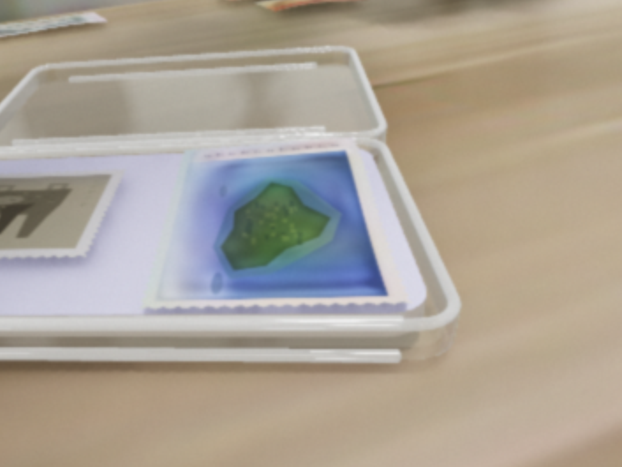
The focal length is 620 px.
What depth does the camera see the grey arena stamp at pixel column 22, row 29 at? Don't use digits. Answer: Twenty-five centimetres
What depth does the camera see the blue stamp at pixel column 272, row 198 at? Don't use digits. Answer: Ten centimetres
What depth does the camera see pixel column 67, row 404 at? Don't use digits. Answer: Six centimetres
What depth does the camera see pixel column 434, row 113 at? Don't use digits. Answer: Fifteen centimetres
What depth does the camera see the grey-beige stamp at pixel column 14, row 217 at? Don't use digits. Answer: Nine centimetres
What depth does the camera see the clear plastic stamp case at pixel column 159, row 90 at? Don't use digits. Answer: Sixteen centimetres
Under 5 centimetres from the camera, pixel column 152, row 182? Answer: No
